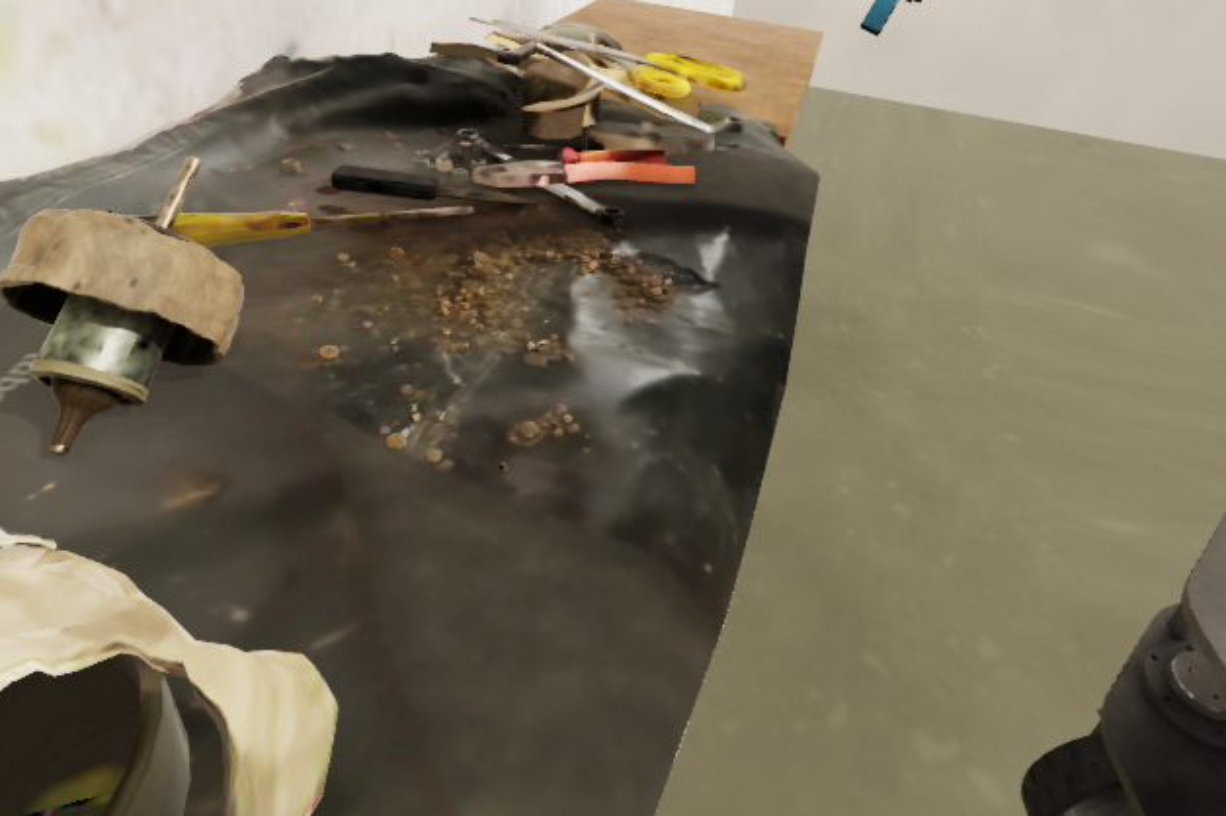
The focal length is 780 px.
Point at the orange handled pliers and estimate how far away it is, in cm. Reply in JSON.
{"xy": [561, 172], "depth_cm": 62.0}
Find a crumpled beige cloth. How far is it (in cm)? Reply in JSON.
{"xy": [30, 588], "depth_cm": 18.8}
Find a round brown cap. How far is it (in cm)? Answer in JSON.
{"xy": [147, 272], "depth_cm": 32.5}
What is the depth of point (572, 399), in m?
0.407
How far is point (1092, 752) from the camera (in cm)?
70.7
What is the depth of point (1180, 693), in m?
0.633
